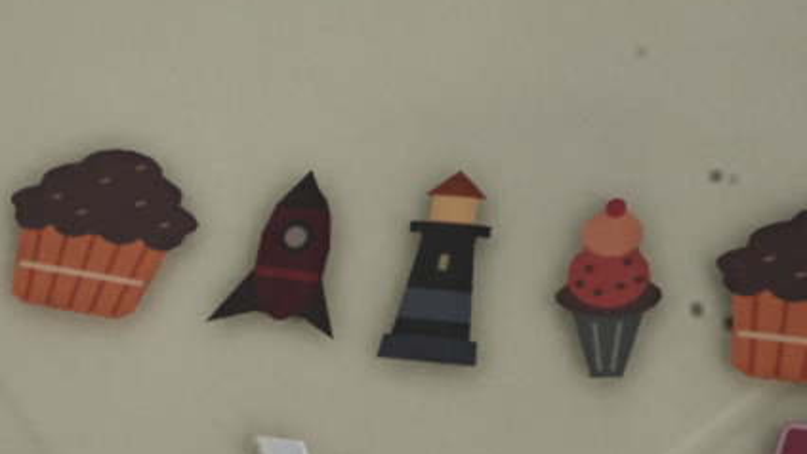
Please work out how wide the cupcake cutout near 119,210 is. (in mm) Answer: roughly 45 mm
